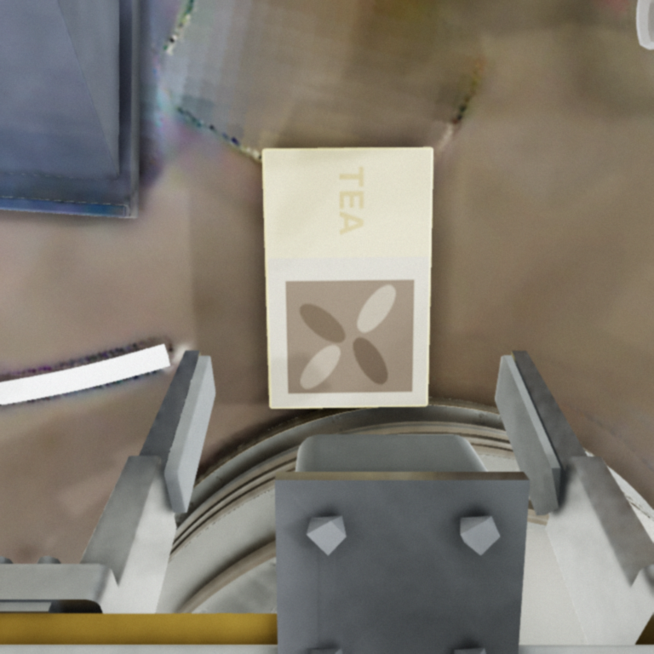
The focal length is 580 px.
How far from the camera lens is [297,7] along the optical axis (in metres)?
0.203

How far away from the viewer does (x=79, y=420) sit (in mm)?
228

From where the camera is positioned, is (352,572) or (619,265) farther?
(619,265)

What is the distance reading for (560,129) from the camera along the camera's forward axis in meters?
0.212

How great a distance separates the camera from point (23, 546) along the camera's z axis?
23.7cm

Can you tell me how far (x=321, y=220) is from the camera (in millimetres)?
195

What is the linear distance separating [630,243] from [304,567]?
0.673ft

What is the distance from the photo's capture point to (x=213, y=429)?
23.0 cm

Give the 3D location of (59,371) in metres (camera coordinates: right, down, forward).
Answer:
(-0.104, 0.017, 0.223)

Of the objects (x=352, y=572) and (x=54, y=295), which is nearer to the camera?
(x=352, y=572)

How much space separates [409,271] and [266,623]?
5.28 inches

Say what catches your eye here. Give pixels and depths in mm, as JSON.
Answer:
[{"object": "white strip", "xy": [8, 391], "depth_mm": 224}, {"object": "printed rectangular packet", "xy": [318, 354], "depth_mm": 203}]

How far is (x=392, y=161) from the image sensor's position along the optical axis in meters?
0.192

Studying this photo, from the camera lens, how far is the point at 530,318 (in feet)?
0.736

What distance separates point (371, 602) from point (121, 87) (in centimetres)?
19.0

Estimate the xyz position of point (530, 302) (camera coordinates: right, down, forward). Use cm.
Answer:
(7.9, -0.9, 22.3)

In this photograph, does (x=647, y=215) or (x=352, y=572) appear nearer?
(x=352, y=572)

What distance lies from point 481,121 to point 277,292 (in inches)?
3.86
